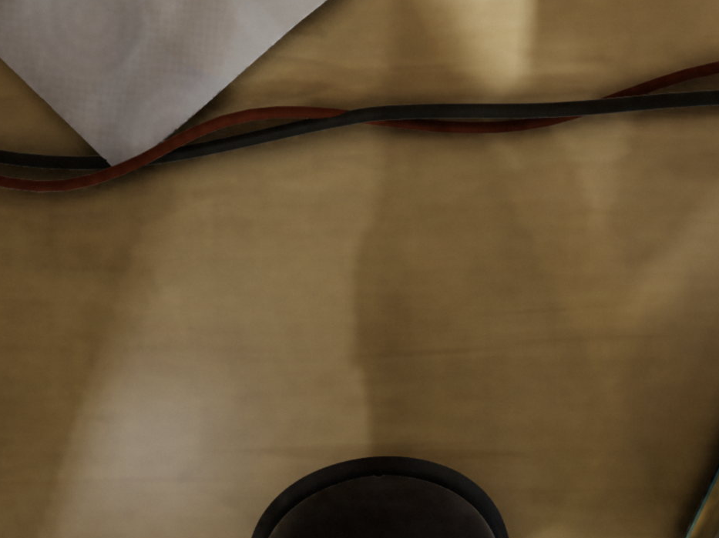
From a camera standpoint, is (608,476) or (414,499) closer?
(414,499)

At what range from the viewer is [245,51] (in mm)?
184

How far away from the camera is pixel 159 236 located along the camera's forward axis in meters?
0.193

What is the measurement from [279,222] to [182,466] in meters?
0.087

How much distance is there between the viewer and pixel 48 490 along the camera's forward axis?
0.639 feet

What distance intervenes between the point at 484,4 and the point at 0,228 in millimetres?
173

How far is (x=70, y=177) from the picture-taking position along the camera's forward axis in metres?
0.194

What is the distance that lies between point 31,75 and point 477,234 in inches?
6.02

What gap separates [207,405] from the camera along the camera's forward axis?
19.2 cm

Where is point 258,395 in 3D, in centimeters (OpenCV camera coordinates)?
(-3.3, 4.1, 19.2)

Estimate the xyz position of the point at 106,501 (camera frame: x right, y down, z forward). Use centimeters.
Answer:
(-8.4, 7.7, 19.4)

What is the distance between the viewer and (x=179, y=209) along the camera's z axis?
19.2 centimetres

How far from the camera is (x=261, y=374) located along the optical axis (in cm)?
19.2

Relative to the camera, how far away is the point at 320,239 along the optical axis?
19.0 cm

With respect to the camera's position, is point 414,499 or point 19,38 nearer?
point 414,499

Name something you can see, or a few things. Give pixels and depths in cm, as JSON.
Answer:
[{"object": "reddish-brown cable", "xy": [186, 134], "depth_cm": 18.1}]

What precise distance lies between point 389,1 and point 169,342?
13.0cm
